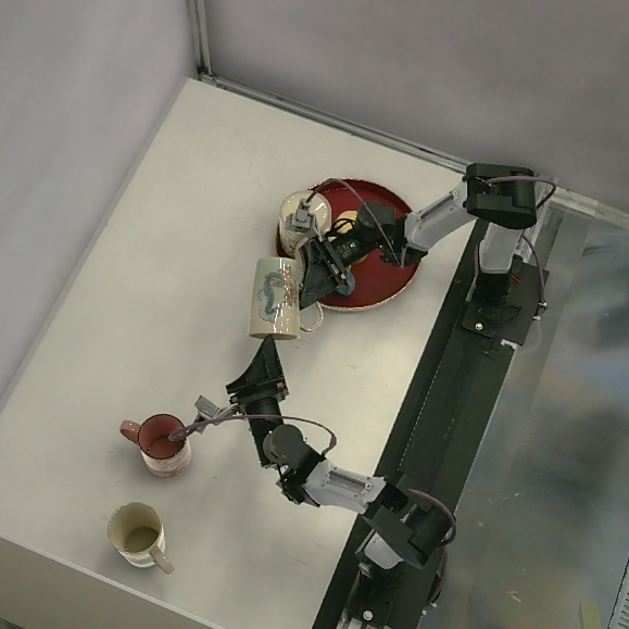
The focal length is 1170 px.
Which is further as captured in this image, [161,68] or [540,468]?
[161,68]

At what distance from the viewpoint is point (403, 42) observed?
229.5 centimetres

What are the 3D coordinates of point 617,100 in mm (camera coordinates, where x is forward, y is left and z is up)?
(2193, -570, 402)

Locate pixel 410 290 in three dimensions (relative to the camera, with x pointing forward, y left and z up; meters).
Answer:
(2.366, -0.194, 0.048)

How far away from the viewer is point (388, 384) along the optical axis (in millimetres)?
2280

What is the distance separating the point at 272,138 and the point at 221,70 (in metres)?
0.241

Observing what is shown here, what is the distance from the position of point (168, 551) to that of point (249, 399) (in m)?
0.386

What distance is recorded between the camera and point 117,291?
92.79 inches

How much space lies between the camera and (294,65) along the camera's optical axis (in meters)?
2.506

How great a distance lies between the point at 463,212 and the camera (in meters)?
2.024

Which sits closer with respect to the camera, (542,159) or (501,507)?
(501,507)

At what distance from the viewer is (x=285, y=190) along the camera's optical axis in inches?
96.87

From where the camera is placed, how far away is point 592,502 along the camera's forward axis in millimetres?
2189

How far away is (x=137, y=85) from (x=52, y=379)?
61.1 cm

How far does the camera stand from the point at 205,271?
2.379m

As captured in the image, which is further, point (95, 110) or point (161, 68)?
point (161, 68)

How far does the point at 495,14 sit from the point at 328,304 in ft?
2.121
